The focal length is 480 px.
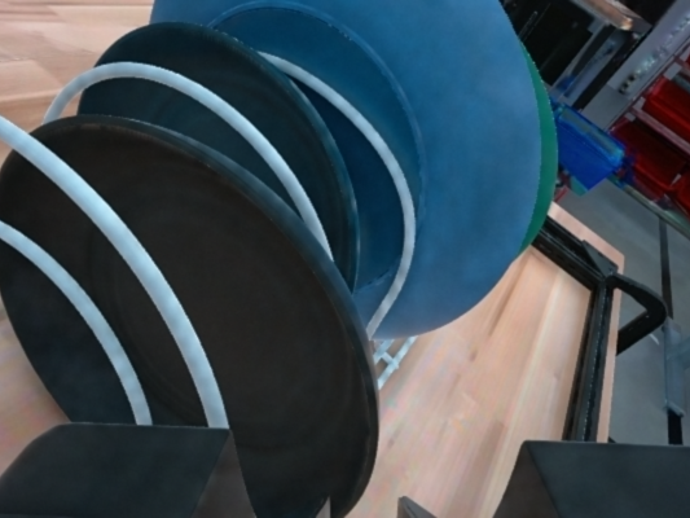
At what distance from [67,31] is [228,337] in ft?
1.49

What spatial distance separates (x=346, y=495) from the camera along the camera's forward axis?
0.19m

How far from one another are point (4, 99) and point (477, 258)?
39.7cm

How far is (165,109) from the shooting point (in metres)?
0.28

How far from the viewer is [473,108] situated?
210 millimetres

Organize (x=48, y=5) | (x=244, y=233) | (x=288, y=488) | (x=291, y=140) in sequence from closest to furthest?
(x=244, y=233) < (x=288, y=488) < (x=291, y=140) < (x=48, y=5)

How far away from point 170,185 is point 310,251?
8.4cm

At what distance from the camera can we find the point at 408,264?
0.25 metres

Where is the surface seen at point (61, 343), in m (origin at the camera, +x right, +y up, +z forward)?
(-0.147, -0.044, 0.252)

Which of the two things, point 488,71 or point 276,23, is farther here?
point 276,23

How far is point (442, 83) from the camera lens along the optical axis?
0.21m

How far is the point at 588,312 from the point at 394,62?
1.564 feet

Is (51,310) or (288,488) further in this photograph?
(51,310)

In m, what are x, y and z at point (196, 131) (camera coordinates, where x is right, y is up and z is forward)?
(-0.084, 0.072, 0.274)

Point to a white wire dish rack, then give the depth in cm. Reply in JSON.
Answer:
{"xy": [179, 317], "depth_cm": 12.6}

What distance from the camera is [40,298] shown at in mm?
242

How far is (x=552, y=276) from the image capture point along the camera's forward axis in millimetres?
606

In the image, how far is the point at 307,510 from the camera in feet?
0.38
